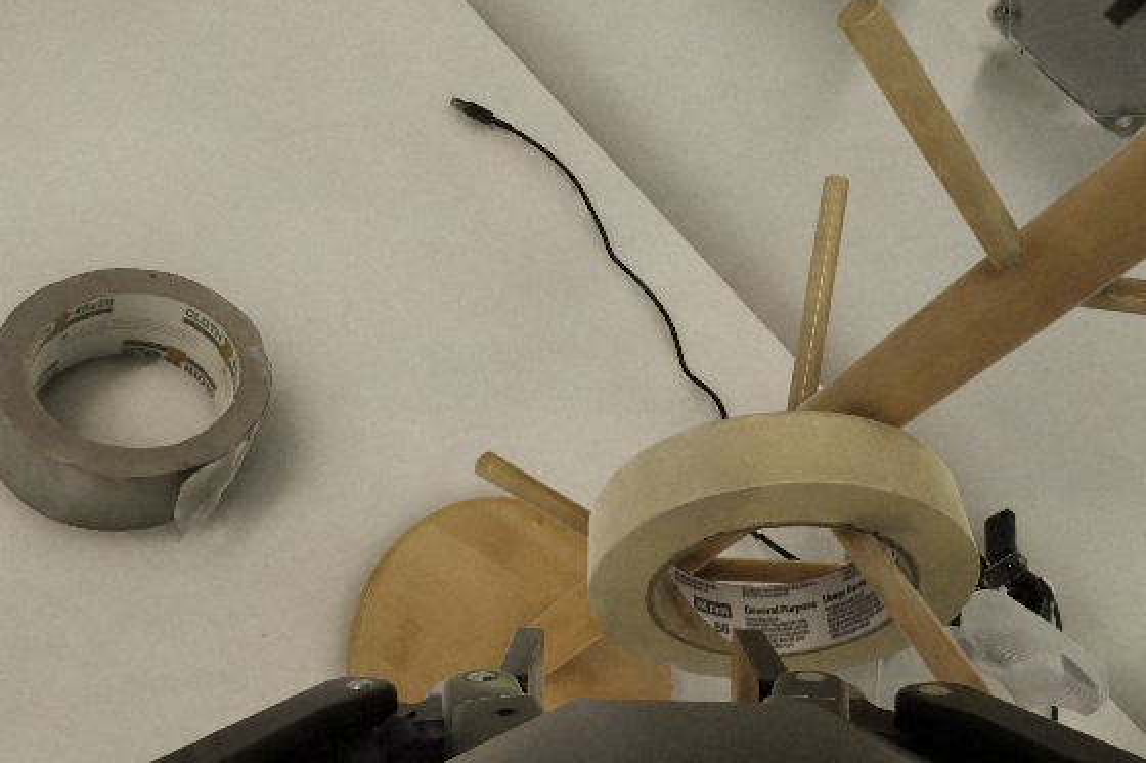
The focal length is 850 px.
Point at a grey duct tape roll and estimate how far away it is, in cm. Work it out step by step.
Pixel: (232, 356)
Endpoints: (109, 531), (142, 270)
Apparent size = √((142 − 109)² + (531 − 270)²) = 263 px
Real size ≈ 11.1 cm
Depth = focal length × real size ÷ apparent size = 850 × 11.1 ÷ 263 = 35.9 cm
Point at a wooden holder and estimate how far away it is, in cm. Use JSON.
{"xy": [1052, 246], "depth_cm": 19.5}
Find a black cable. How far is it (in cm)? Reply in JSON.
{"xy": [467, 111], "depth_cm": 63.3}
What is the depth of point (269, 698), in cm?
34.7
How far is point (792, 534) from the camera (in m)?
0.553
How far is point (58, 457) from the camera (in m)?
0.314
